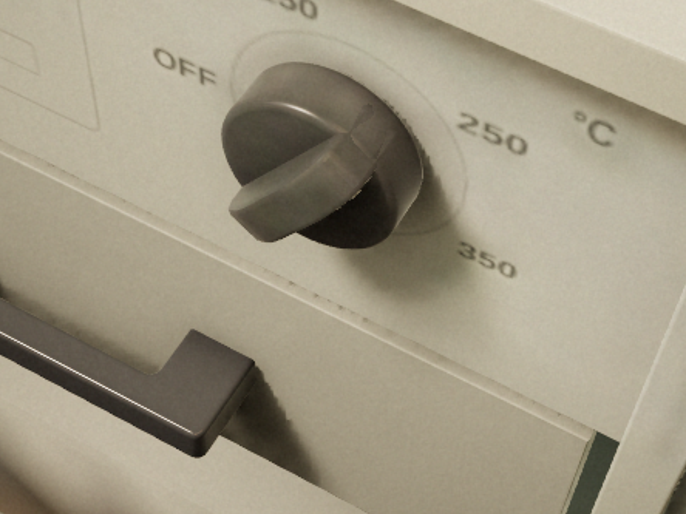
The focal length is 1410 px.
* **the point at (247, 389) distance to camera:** 37.0 centimeters
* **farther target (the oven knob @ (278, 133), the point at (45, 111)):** the point at (45, 111)
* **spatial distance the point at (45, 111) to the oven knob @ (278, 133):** 8.8 centimeters
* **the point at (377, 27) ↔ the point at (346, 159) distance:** 2.4 centimeters
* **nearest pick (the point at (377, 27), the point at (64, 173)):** the point at (377, 27)
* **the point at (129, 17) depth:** 28.4 centimeters
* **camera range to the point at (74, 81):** 31.2 centimeters
